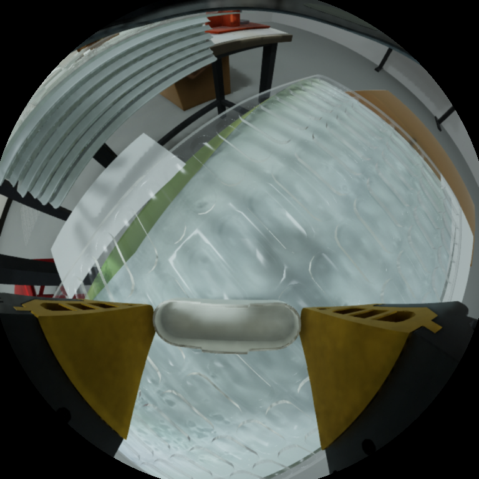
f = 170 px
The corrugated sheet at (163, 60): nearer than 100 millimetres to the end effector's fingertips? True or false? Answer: false
